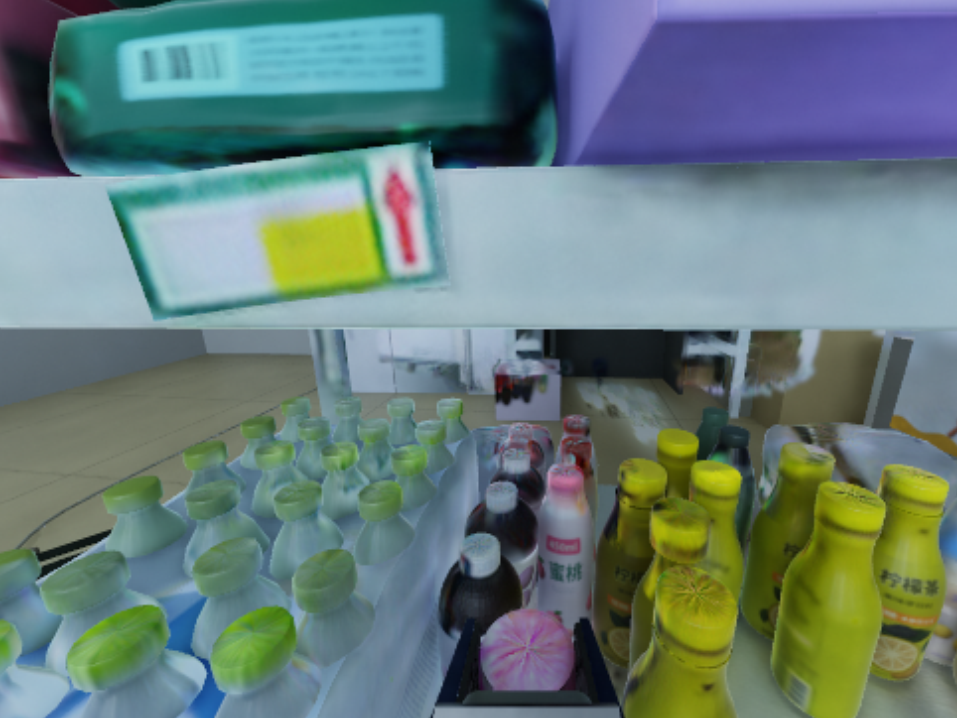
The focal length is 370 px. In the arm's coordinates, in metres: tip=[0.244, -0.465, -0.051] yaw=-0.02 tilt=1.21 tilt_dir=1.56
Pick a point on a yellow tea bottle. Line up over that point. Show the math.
Yellow tea bottle: at (830, 653)
Spot straight below the gripper: (527, 677)
Gap right in the picture: about 0.250 m
Gap up in the picture: about 0.125 m
Picture right, in the arm's axes = (cos(yaw), sin(yaw)) = (cos(-0.02), sin(-0.02)) = (1.000, -0.020)
Picture up, in the arm's axes = (-sin(yaw), cos(yaw)) = (0.020, 1.000)
Move = gap right * picture right + gap up * picture up = 0.250 * (1.000, -0.020) + 0.125 * (0.020, 1.000) = (0.253, 0.120) m
New position = tip + move = (0.244, -0.465) + (0.253, 0.120) = (0.497, -0.345) m
Distance to move = sqrt(0.253^2 + 0.120^2) = 0.280 m
Lined up before moving (within 0.02 m)? 0.280 >= 0.02, so no
